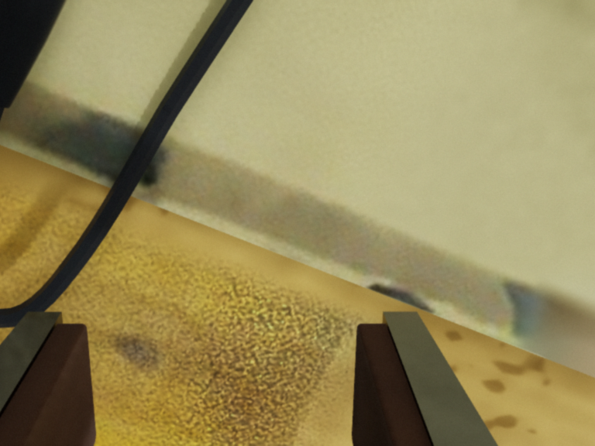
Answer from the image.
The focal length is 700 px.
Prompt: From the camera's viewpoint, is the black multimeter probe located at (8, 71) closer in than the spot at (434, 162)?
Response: yep

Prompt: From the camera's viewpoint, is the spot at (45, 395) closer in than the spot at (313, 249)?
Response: yep

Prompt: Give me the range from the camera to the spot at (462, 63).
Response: approximately 4.7 inches

